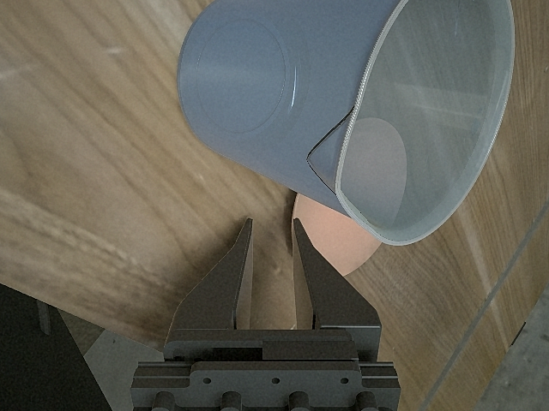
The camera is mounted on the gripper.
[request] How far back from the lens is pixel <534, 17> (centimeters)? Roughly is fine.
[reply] 34 centimeters
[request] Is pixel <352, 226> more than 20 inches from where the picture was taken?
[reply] Nope
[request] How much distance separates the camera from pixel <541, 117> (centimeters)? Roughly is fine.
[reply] 43 centimeters
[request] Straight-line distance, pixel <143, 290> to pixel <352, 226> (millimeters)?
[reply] 138 millimeters
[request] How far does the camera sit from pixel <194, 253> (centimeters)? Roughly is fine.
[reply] 20 centimeters
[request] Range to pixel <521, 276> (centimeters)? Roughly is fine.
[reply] 58 centimeters
